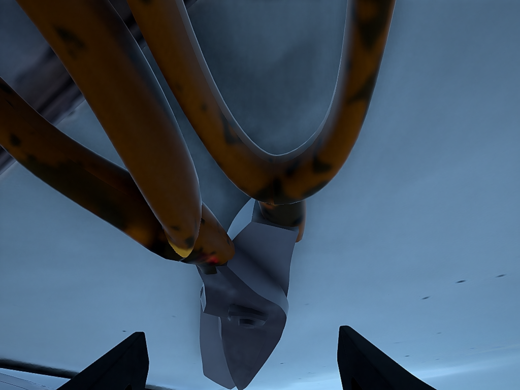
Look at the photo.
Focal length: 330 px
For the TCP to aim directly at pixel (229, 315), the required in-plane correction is 5 mm to the left and 7 mm up.
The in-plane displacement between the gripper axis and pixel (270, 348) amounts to 10 mm to the right and 26 mm down.
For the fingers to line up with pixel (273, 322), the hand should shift 11 mm to the right.
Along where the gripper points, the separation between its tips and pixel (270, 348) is 25 mm.
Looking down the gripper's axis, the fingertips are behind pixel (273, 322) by 12 mm.
